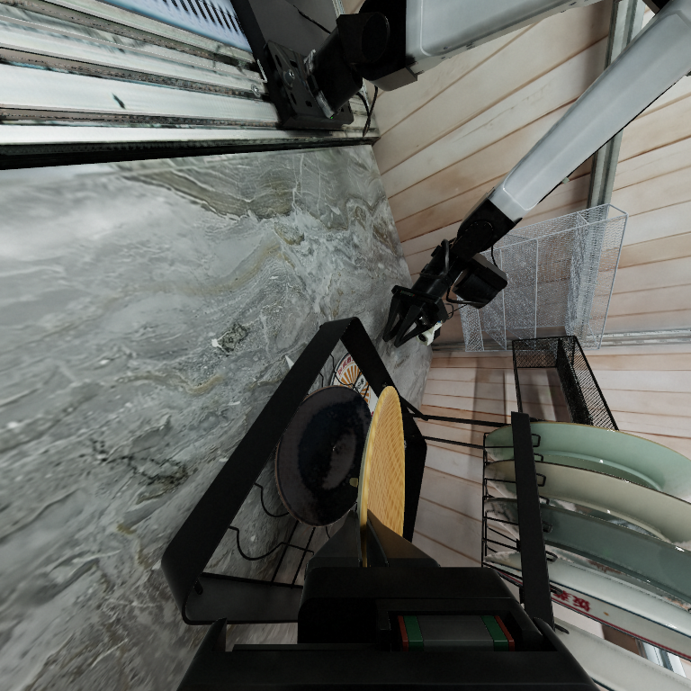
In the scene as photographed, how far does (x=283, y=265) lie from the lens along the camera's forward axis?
28.5cm

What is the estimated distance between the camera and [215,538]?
0.464 feet

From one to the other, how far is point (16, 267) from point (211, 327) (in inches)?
4.32

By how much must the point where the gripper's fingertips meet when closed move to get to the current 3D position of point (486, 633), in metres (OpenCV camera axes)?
(0.029, -0.042, -0.086)

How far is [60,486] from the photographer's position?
134 mm

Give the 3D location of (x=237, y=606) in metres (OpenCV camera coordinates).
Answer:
(-0.082, 0.199, 0.159)

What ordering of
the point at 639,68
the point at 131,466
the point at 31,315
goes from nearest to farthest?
the point at 31,315
the point at 131,466
the point at 639,68

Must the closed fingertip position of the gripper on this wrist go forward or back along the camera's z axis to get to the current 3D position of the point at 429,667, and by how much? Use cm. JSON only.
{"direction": "back", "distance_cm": 9.3}

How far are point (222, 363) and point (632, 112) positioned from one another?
49.2cm

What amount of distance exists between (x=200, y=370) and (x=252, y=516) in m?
0.171

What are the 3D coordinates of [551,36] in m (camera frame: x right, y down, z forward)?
(0.382, -0.572, 0.388)

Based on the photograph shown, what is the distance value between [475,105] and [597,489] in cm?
73.9

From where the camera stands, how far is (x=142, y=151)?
196mm

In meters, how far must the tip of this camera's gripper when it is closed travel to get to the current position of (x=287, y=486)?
0.105

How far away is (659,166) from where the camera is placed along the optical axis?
42.5 centimetres

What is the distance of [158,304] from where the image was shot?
17.8cm

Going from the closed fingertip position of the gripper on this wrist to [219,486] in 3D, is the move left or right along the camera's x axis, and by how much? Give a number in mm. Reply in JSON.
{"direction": "left", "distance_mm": 115}

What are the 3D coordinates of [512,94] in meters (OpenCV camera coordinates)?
(0.354, -0.534, 0.445)

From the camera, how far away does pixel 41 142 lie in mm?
138

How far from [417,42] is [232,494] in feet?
1.649

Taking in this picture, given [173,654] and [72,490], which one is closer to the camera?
[72,490]

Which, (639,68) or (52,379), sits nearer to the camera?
(52,379)

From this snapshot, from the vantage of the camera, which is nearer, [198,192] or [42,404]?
[42,404]

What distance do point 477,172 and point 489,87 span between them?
0.470ft

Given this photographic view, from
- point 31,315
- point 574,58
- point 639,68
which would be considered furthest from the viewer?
point 574,58

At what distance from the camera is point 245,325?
237 mm

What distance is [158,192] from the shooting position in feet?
0.603
